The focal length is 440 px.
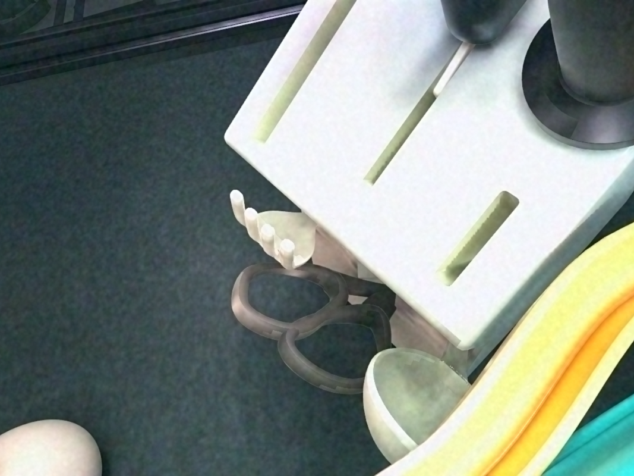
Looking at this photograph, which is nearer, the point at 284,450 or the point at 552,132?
the point at 552,132

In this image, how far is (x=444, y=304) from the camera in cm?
7.6

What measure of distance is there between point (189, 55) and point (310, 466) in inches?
9.89

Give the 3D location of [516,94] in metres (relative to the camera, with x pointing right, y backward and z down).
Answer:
(0.033, -0.073, -0.024)

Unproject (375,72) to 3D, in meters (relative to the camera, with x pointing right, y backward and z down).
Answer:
(0.011, -0.086, -0.032)

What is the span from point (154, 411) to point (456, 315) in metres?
0.143

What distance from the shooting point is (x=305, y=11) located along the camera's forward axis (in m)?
0.095

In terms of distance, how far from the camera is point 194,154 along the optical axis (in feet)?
0.791

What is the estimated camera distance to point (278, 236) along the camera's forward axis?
120 millimetres

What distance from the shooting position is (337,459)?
0.160 meters

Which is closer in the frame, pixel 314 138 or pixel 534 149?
pixel 534 149

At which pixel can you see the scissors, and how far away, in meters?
[338,290], 0.131 meters

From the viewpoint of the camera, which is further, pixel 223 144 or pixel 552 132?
pixel 223 144

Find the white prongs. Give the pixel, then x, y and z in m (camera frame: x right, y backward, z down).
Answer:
[279, 229], at (-0.010, -0.123, -0.002)

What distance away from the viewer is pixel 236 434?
0.547 feet

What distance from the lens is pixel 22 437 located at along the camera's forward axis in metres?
0.138

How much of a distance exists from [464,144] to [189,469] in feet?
0.494

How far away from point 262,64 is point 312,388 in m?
0.197

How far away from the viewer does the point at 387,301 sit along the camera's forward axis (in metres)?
0.140
